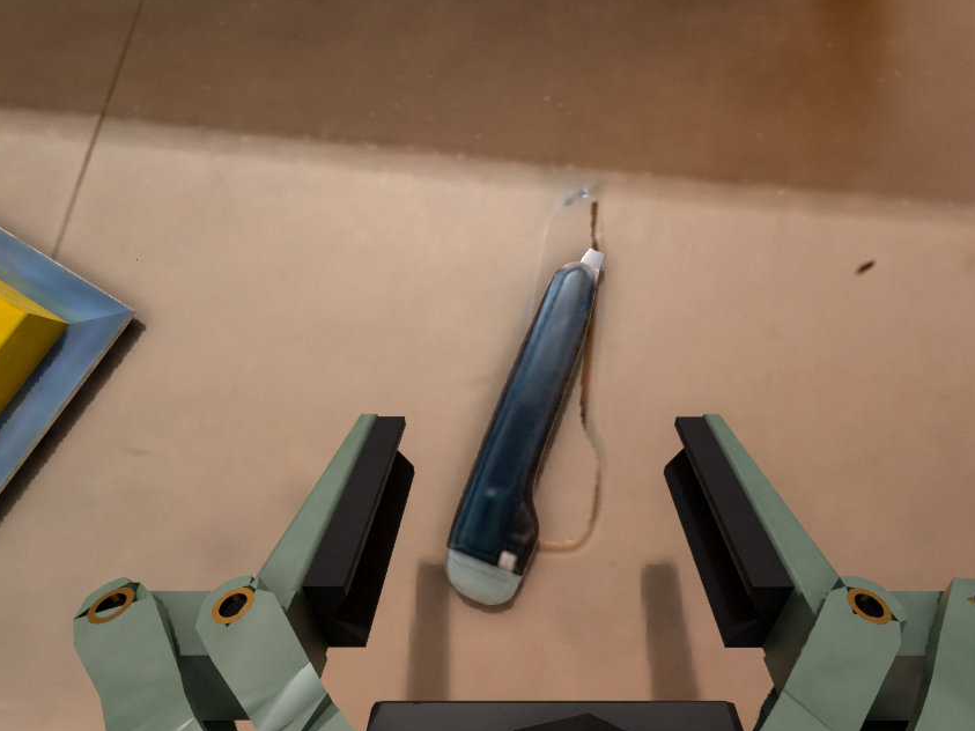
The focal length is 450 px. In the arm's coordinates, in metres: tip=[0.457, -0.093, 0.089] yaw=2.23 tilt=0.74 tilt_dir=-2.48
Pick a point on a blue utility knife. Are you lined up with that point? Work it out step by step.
Blue utility knife: at (510, 452)
Where the gripper would land, going straight down: (535, 425)
Error right in the image ≈ -0.010 m
Error up in the image ≈ -0.011 m
Image right, in the arm's axes = (cos(yaw), sin(yaw)) = (cos(2.23), sin(2.23)) = (-0.612, 0.790)
Image up, in the arm's axes = (-sin(yaw), cos(yaw)) = (-0.790, -0.612)
Move = error right · image right + error up · image up = -0.010 · (-0.612, 0.790) + (-0.011) · (-0.790, -0.612) = (0.015, -0.001) m
Target = tip + move = (0.457, -0.093) + (0.015, -0.001) = (0.472, -0.094) m
Length of the move = √(0.015² + (-0.001)²) = 0.015 m
Lined up (within 0.02 m)? 0.015 < 0.02, so yes
